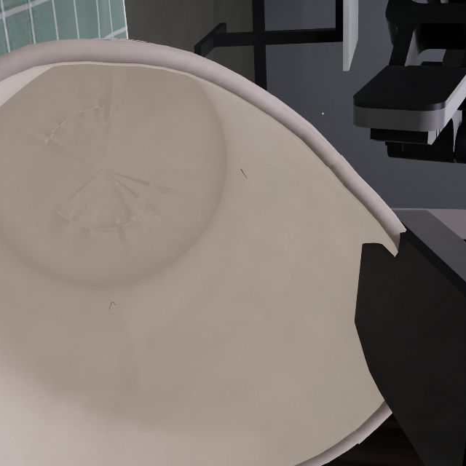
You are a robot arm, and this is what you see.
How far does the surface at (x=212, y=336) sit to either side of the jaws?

right 1.6 cm

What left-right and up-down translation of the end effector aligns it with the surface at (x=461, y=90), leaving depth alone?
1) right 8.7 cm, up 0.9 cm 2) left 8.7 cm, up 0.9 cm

1

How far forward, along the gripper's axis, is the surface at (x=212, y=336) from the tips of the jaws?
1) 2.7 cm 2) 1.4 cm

1

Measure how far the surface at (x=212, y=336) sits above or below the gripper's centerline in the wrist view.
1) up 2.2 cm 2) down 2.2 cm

2

